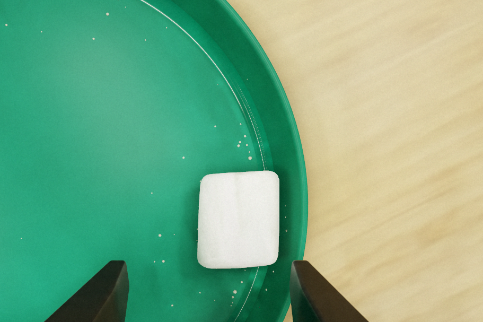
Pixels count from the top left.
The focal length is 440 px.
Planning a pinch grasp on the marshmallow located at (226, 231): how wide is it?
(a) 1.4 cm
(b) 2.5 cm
(b) 2.5 cm
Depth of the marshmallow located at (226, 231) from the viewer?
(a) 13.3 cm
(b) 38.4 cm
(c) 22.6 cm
(a) 13.3 cm
